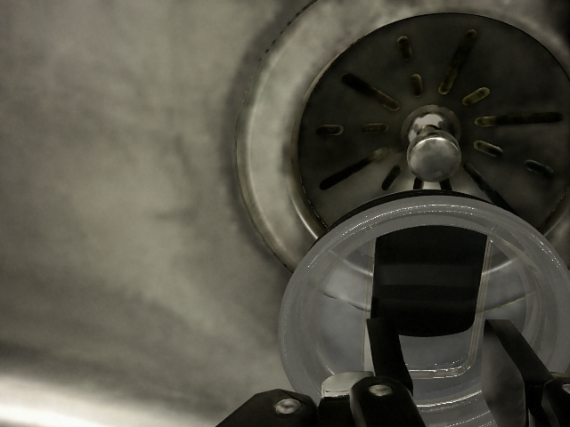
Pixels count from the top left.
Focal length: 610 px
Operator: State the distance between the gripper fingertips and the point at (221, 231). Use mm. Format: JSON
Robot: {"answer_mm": 74}
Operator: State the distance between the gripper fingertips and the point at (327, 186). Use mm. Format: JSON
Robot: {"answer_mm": 60}
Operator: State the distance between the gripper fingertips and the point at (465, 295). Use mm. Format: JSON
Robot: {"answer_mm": 25}
